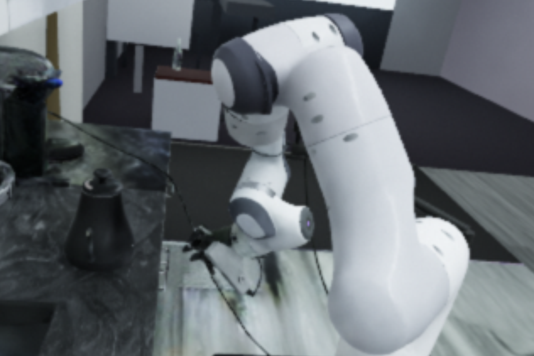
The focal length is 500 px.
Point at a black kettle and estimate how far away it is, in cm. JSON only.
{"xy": [108, 250], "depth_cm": 101.4}
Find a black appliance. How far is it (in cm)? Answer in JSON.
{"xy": [14, 73], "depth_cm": 128.4}
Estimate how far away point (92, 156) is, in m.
1.578
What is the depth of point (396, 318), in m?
0.511
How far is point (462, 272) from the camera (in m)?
0.621
